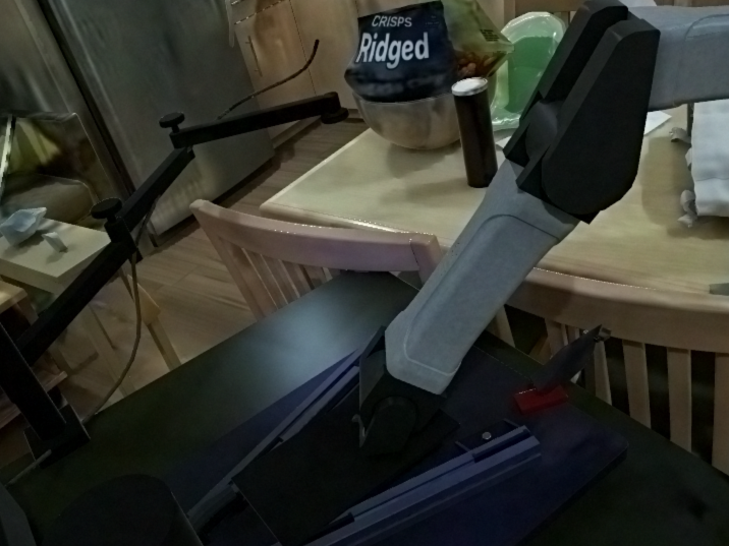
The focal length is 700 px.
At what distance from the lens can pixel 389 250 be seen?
0.91m

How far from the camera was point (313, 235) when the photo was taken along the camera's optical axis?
37.16 inches

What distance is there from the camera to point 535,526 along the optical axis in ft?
1.85

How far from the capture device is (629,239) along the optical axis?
3.150ft

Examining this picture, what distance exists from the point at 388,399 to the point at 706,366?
0.80 metres

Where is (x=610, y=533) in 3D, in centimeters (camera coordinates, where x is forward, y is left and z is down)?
(56.4, -19.9, 21.2)

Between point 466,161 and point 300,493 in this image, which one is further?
point 466,161

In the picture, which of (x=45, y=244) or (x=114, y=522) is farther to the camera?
(x=45, y=244)

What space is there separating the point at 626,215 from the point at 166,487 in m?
0.95

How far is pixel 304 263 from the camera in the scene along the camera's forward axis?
1001 mm

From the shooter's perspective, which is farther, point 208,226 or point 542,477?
point 208,226

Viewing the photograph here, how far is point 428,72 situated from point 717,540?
2.784 ft

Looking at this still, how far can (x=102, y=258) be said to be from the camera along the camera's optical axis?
87.3cm

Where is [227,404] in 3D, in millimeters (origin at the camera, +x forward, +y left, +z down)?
(802, 158, 152)

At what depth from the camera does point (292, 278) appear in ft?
3.50

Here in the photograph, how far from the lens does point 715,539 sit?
1.773 ft

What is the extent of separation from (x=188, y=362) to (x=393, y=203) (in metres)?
0.48
